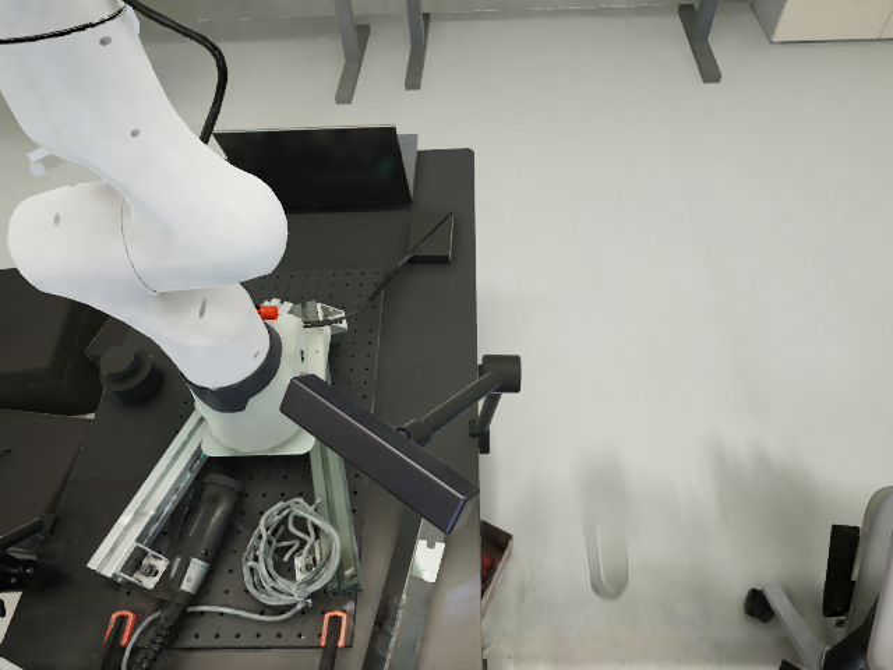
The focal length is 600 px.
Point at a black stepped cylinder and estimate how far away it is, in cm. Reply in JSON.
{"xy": [122, 371], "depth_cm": 90.5}
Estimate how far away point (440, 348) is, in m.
0.981
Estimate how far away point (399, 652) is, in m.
0.706
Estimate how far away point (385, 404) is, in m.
0.925
